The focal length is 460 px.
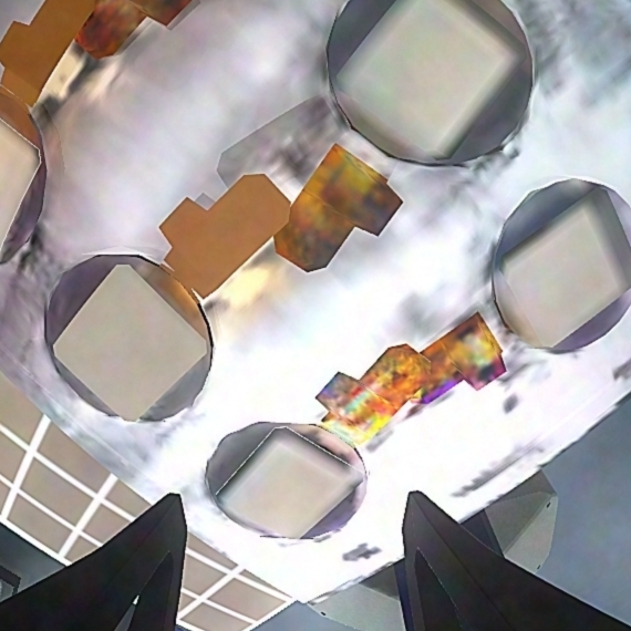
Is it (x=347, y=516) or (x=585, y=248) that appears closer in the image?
(x=585, y=248)

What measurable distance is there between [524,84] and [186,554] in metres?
0.197

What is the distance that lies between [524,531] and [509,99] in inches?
28.61

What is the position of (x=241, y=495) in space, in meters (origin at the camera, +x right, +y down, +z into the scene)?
(-0.020, 0.047, 0.113)

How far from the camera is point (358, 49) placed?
0.253 ft

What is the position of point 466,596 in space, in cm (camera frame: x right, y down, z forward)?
(2.4, 4.6, 6.3)

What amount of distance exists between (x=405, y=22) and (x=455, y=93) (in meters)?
0.017

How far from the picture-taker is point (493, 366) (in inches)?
3.94

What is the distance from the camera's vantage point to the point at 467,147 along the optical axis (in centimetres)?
8.4

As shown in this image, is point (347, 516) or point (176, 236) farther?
point (347, 516)

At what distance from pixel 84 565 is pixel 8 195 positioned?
7.7 cm

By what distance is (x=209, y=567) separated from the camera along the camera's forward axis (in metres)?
0.173

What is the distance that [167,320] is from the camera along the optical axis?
9.6 centimetres

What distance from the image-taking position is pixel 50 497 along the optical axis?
0.527 feet

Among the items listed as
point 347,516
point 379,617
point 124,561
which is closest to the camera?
point 124,561

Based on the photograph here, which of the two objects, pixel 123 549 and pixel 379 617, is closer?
pixel 123 549

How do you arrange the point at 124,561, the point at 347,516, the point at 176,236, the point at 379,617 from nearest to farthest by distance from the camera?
the point at 124,561 → the point at 176,236 → the point at 347,516 → the point at 379,617

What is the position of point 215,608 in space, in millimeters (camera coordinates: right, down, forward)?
(-50, 137, 185)

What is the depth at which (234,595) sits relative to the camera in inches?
7.10

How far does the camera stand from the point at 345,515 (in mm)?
117

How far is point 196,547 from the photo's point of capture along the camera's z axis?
168 mm

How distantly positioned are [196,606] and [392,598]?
53.0cm
